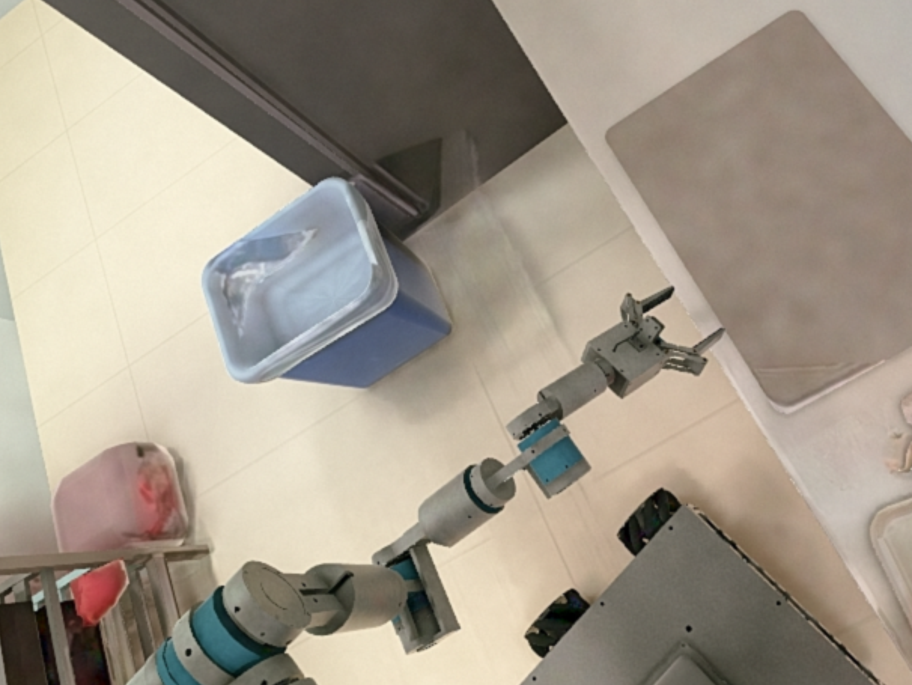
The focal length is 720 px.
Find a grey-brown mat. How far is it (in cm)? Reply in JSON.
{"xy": [781, 130], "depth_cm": 121.1}
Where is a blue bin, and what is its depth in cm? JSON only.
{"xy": [352, 307], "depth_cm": 174.6}
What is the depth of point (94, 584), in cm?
188.8
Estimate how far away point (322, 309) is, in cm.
203.2
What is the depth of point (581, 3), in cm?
140.6
